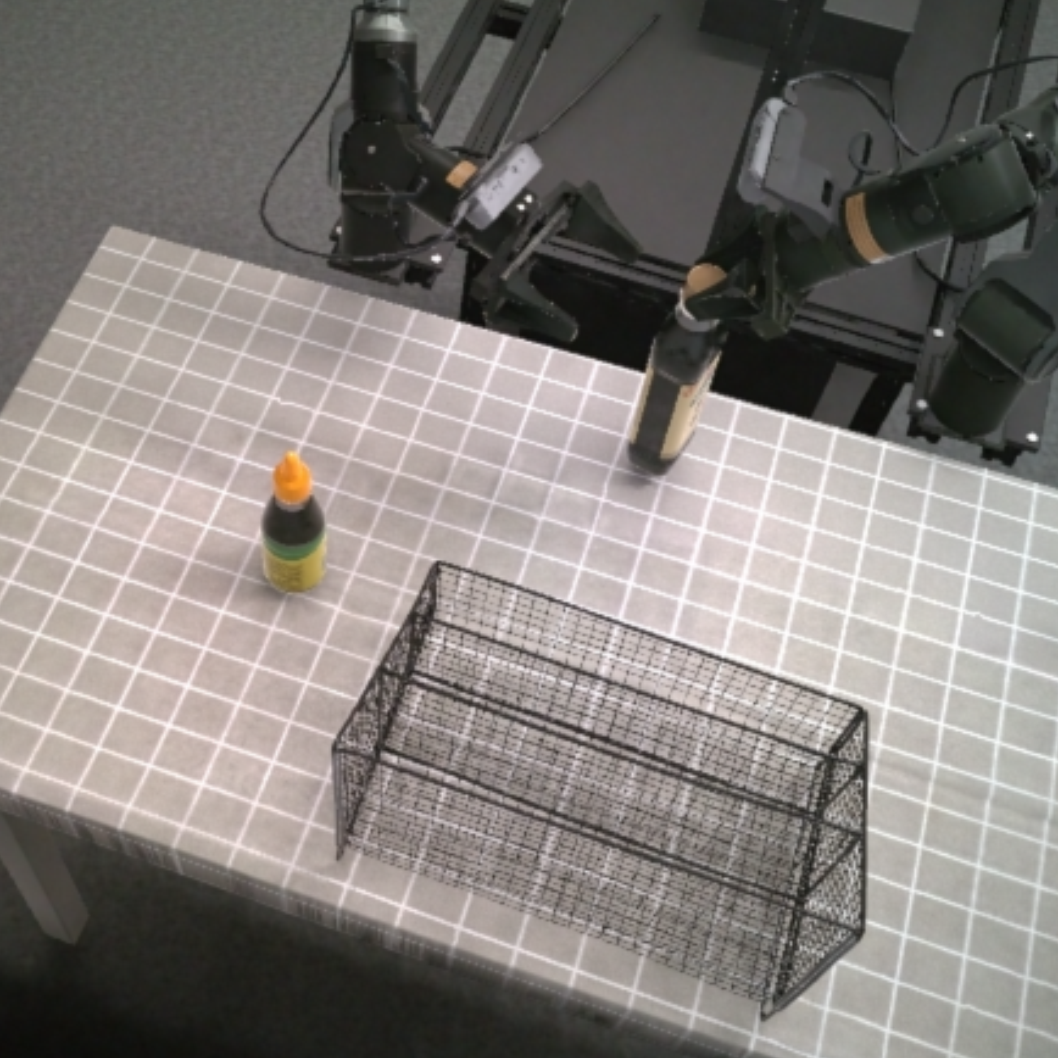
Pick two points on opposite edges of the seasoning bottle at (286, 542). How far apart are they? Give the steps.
Actual span: about 5.6 cm
Edge pixels: (260, 542), (326, 542)
Apparent span = 326 - 260 = 66 px
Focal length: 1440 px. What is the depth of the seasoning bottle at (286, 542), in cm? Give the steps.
Depth = focal length * actual span / apparent span = 1440 * 5.6 / 66 = 122.2 cm
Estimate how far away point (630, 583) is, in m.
1.295
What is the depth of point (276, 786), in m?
1.191
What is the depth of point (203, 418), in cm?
138.0
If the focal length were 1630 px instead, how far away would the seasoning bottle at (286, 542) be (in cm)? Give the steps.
Depth = focal length * actual span / apparent span = 1630 * 5.6 / 66 = 138.3 cm
